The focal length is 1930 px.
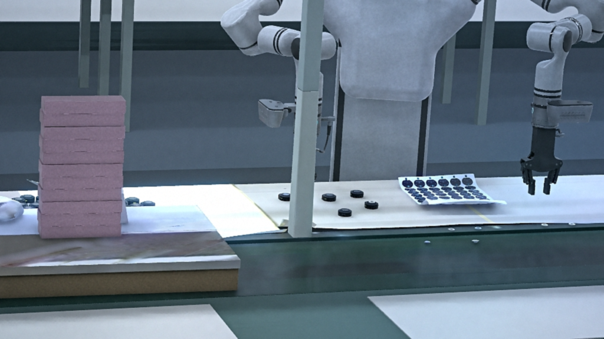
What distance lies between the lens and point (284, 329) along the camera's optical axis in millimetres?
3360

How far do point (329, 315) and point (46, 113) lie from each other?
631 mm

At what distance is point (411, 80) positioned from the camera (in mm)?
4283

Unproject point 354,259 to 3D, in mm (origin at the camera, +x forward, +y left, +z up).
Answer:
(3806, -104, -177)

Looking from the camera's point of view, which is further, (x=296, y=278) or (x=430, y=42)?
(x=430, y=42)

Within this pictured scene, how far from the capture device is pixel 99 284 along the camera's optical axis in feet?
11.386

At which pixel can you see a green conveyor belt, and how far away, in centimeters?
(436, 262), 381.5 centimeters

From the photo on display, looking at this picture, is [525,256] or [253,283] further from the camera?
[525,256]

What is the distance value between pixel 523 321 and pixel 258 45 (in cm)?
96.4

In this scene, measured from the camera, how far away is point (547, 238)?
4.024 meters

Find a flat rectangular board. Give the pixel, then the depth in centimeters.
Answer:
[140, 265], 347.2 centimeters

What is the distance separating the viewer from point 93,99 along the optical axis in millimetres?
3539

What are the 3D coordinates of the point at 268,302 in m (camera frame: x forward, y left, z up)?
(3.497, 0.061, -0.241)

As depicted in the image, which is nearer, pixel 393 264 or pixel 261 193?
pixel 393 264

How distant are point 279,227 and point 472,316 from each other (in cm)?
61.6

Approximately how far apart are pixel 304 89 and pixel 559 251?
623 mm

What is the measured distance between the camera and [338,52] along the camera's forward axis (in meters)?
4.458

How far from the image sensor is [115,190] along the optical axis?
11.769ft

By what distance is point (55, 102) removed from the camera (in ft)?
11.512
